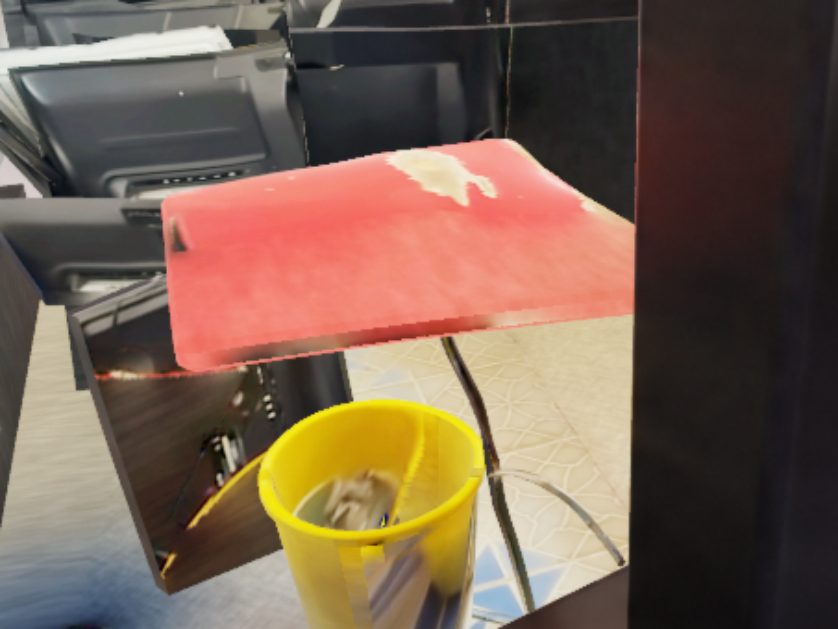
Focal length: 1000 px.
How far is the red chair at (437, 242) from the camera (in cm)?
90.0
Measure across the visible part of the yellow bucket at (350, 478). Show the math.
Physical size ≈ 27.1 cm
Opposite edges: (268, 514), (476, 514)
Apparent size = 476 - 268 = 208 px
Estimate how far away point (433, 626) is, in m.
1.371
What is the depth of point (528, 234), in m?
0.921
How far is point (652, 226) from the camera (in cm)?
63.7
